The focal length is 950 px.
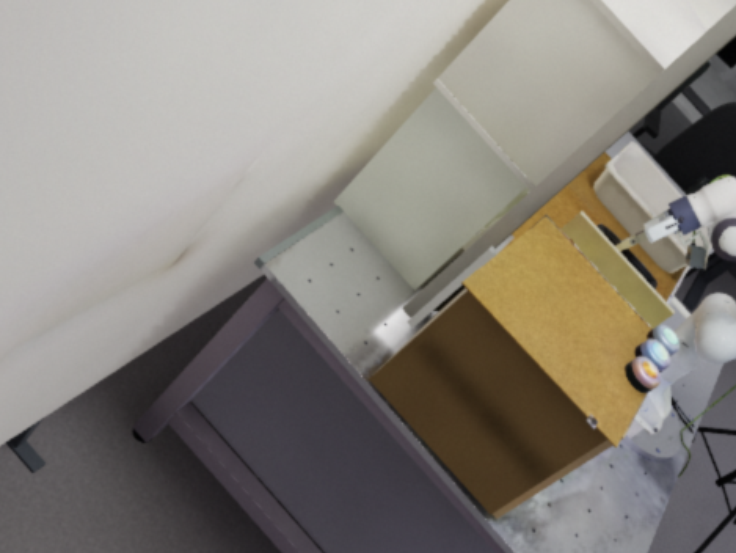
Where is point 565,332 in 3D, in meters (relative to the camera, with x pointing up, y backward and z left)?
(-0.113, -1.898, -0.399)

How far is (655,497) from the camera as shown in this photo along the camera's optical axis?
8.101ft

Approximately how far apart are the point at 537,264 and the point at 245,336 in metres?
0.72

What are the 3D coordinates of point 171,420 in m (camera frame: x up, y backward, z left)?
(-0.378, -2.518, 0.516)

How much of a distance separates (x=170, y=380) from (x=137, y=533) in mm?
487

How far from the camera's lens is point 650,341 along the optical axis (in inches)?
78.19

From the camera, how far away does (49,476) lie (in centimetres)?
242.1

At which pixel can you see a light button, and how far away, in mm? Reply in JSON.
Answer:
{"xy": [637, 371], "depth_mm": 1908}

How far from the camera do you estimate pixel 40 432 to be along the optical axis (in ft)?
8.12

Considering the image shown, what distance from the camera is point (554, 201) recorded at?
263.4 cm

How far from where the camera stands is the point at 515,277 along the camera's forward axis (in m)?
1.91

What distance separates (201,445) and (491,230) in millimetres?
982

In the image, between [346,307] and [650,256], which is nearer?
[346,307]

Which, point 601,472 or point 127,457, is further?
point 127,457

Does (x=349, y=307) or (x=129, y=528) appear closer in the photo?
(x=349, y=307)

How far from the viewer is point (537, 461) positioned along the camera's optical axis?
6.358 ft

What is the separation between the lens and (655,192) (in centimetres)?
295.5

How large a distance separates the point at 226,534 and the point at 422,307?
35.10 inches
